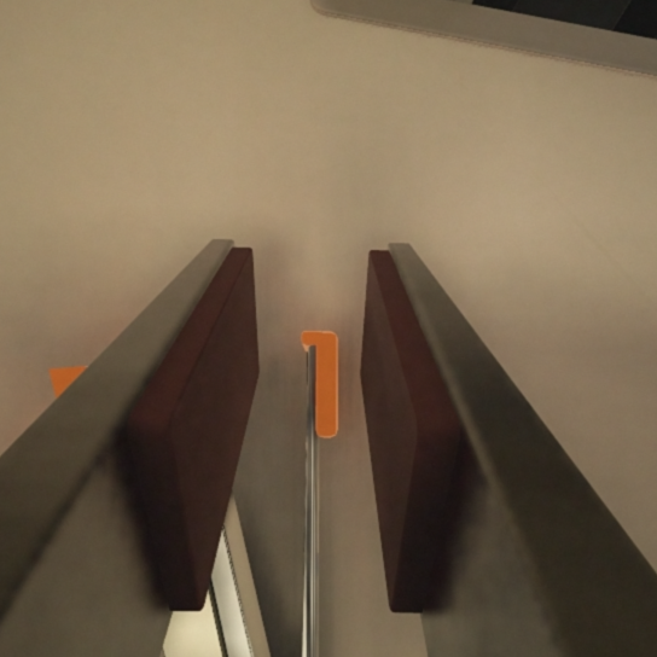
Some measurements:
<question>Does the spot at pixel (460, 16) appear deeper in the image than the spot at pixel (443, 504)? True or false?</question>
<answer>True.</answer>
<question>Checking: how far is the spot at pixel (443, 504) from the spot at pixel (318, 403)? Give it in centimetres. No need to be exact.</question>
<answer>4</answer>
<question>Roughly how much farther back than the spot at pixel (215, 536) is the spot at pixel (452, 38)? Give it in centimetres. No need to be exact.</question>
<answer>6</answer>
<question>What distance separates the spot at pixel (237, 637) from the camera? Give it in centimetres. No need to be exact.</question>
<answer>7</answer>
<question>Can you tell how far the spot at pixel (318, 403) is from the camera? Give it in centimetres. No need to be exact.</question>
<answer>8</answer>
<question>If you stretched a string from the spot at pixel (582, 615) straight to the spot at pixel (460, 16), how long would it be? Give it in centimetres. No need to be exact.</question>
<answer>12</answer>
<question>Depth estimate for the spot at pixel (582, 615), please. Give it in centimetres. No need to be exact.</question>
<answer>2</answer>
